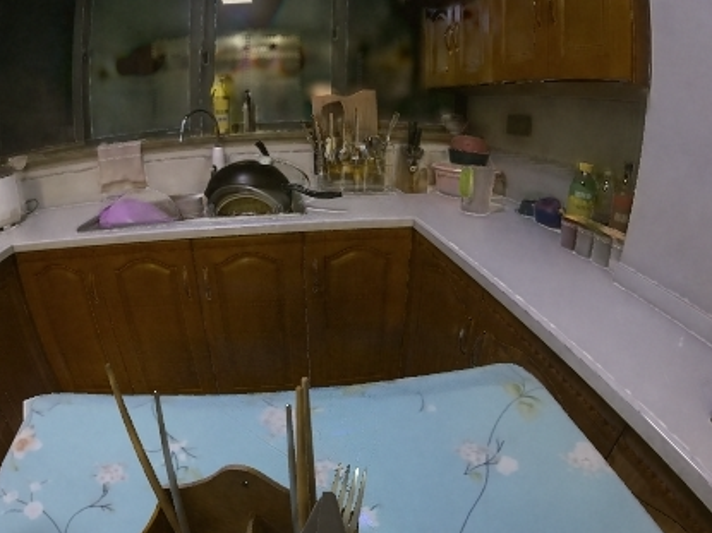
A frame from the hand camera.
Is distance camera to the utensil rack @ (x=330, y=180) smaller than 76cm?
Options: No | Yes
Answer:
No
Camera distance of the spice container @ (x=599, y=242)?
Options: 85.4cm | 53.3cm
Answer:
85.4cm
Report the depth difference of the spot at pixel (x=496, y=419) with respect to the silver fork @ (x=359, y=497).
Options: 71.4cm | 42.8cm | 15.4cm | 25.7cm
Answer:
25.7cm
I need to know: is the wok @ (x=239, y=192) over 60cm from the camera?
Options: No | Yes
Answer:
Yes
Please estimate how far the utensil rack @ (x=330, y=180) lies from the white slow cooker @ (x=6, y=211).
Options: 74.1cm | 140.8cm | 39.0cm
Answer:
140.8cm
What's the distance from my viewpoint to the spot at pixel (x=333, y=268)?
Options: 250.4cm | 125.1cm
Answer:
125.1cm
